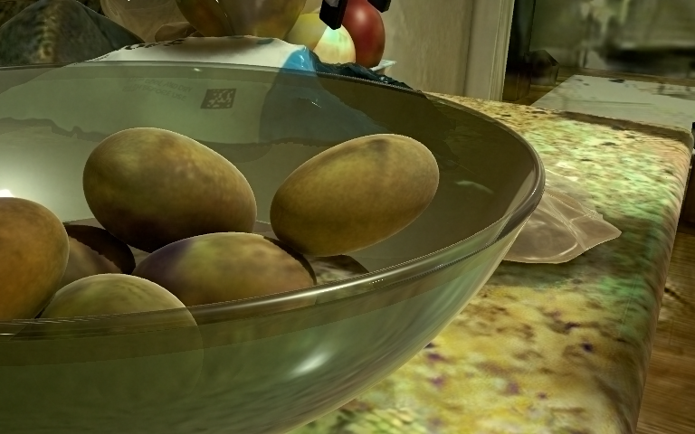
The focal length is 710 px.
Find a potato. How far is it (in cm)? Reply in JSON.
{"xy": [153, 182], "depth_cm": 28.1}
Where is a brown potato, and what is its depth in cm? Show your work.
Position in the image: (349, 216)
Edge pixels: (275, 234), (433, 156)
Apparent size = √((433 − 275)² + (234 − 156)²) = 176 px
Actual size ≈ 7.3 cm
Depth = focal length × actual size / apparent size = 710 × 7.3 / 176 = 29.4 cm
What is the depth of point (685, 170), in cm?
64.5
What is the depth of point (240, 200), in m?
0.318
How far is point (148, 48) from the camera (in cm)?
49.6
